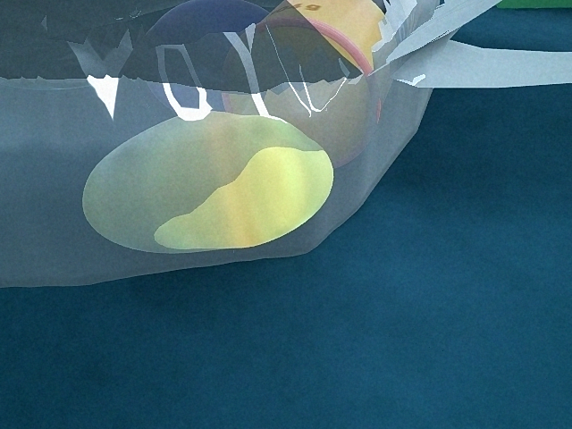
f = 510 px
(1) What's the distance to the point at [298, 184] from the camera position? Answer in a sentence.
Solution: I'd estimate 5.6 inches.
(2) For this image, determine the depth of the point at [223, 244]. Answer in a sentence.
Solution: That's 6.2 inches.
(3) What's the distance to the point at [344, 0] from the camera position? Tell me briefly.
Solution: About 7.3 inches.
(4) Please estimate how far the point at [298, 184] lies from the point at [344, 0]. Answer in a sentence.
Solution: It's about 3.3 inches.
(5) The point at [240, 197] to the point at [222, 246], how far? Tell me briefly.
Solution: Best guess: 0.8 inches.
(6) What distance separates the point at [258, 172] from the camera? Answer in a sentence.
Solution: Its depth is about 5.6 inches.
